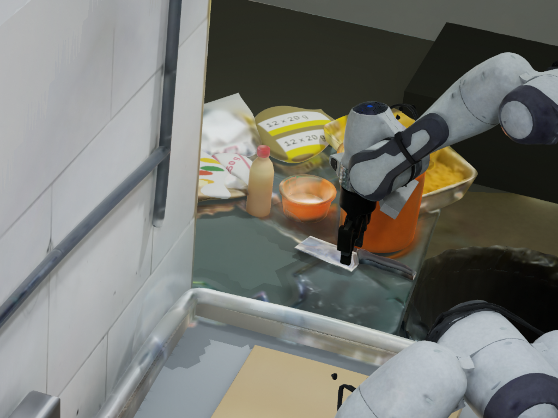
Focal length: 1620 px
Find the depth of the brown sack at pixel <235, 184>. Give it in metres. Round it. 3.6 meters
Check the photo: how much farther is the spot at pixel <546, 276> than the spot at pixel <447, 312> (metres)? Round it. 1.7 meters
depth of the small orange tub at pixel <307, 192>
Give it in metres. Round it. 3.6 meters
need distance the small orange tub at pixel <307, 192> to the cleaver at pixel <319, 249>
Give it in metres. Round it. 0.2 meters
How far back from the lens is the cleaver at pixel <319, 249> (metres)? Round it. 3.5 meters
